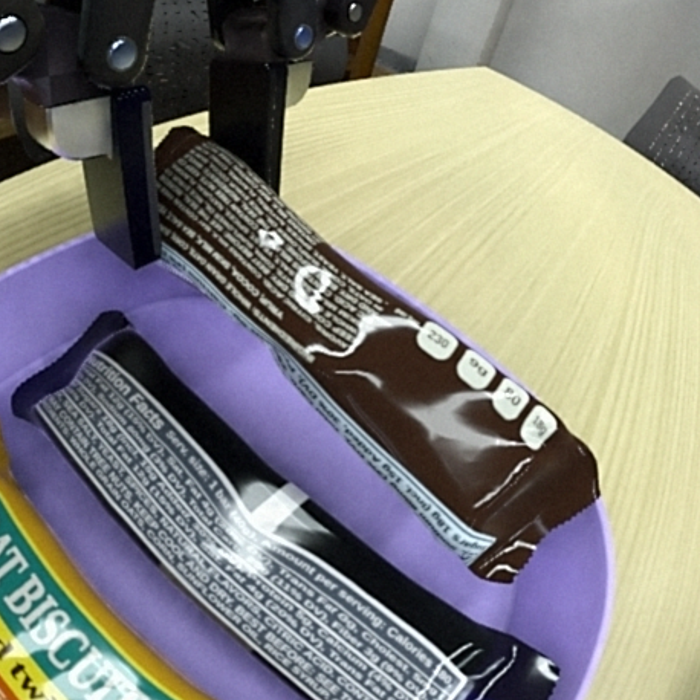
Find the distance between the gray chair at (648, 130) and the black snack bar at (248, 528). Give it in cm. Use a full sentence.
Answer: The gray chair at (648, 130) and the black snack bar at (248, 528) are 89.9 centimeters apart.
Tell me which of the brown snack bar at (485, 477) and the gray chair at (648, 130) is more distant from the lens. Use a full sentence.
Answer: In terms of distance to the camera, between the brown snack bar at (485, 477) and the gray chair at (648, 130) the larger belongs to the gray chair.
Camera-wise, the surface at (236, 37) or the orange snack bar at (17, 633), which is closer? Use a full sentence.
Answer: Of the two, the surface at (236, 37) and the orange snack bar at (17, 633), the one nearest the camera is the orange snack bar at (17, 633).
Give me the range from the camera to the black snack bar at (248, 528). Give it in cm. Use a full sentence.
Answer: From the lens, the black snack bar at (248, 528) is about 8.7 centimeters away.
Measure how far the brown snack bar at (485, 477) and the surface at (554, 181) are from each other. Give it in cm. Use a full sentence.
Answer: The surface at (554, 181) lies at a distance from the brown snack bar at (485, 477) of about 31.4 centimeters.
What's the as-the-crow-flies distance from the surface at (71, 462) to the orange snack bar at (17, 633)? Give it in cm. Use a full sentence.
Answer: Going straight from the surface at (71, 462) to the orange snack bar at (17, 633) covers 4.4 centimeters.
For my depth test, please say which of the surface at (71, 462) and the surface at (554, 181) is the farther object. Use a full sentence.
Answer: Depth comparison of the surface at (71, 462) and the surface at (554, 181): the farther is the surface at (554, 181).
depth of the surface at (159, 321)
Give it in cm. Use a full sentence.
Answer: The surface at (159, 321) has a depth from the camera of 13.9 centimeters.
